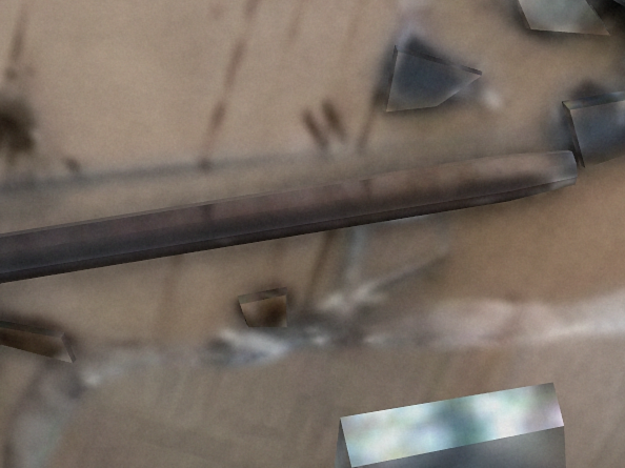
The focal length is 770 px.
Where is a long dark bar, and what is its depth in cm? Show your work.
Pixel: (137, 228)
Edges: (282, 189), (290, 236)
Span in the image = √((290 − 282)² + (236 − 189)²) = 48 px
Actual span ≈ 1.5 cm
Depth = focal length × actual span / span in the image = 770 × 1.5 / 48 = 24.1 cm
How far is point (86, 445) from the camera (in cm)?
28.6
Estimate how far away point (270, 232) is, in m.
0.245
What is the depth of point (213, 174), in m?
0.262
